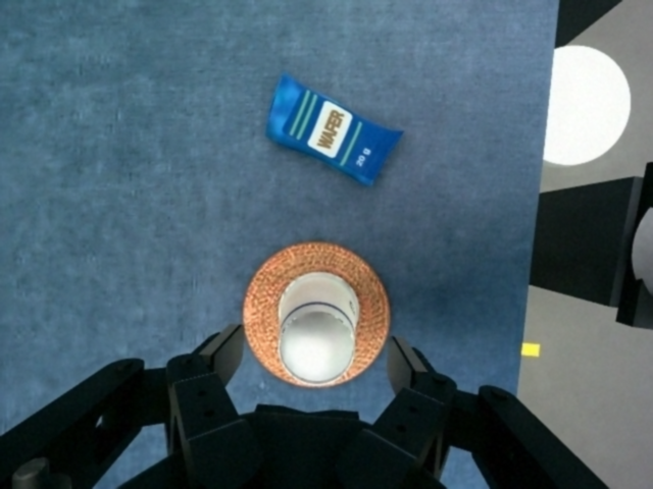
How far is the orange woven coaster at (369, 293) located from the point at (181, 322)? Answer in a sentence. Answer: The orange woven coaster at (369, 293) and the point at (181, 322) sit about 208 mm from each other.
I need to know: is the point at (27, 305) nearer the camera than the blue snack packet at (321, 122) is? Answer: no
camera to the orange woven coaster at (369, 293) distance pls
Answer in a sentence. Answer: The camera is separated from the orange woven coaster at (369, 293) by 275 mm.
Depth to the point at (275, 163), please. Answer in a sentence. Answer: The point at (275, 163) has a depth from the camera of 274 mm.
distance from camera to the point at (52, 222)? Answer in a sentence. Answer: Along the camera's viewing axis, the point at (52, 222) is 280 mm out.
